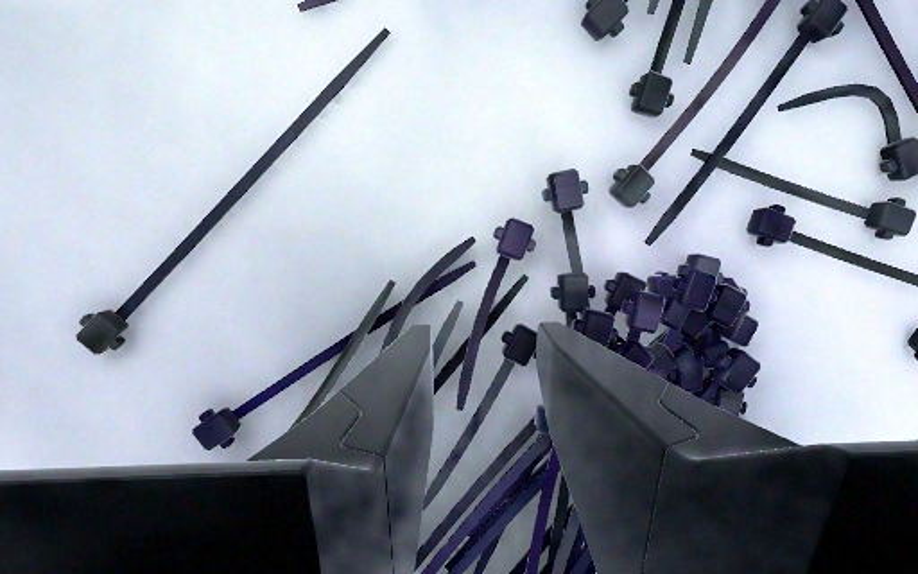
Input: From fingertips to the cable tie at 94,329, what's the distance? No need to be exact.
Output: 9 centimeters, roughly.
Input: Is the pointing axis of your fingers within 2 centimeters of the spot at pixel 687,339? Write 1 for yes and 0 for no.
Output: 0
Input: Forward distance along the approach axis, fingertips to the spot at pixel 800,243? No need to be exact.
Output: Close to 3 centimeters.
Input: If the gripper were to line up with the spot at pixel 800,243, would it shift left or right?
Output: Going by the photo, right.
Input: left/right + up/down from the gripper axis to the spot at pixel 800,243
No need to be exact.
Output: Move the gripper 9 centimeters right and 1 centimeter up.
